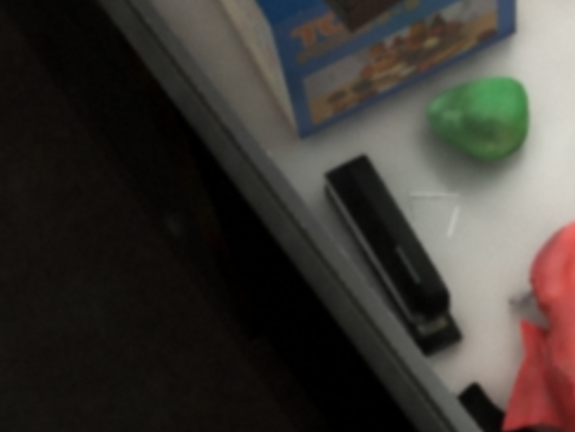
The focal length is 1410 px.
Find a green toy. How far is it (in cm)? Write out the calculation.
Location: (484, 123)
Opposite edges: (426, 119), (529, 119)
Apparent span = 529 − 426 = 103 px
Actual span ≈ 7.9 cm
Depth = focal length × actual span ÷ apparent span = 1410 × 7.9 ÷ 103 = 108.1 cm
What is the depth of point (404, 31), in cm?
109.6
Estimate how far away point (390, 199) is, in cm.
107.8
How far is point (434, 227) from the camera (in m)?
1.11
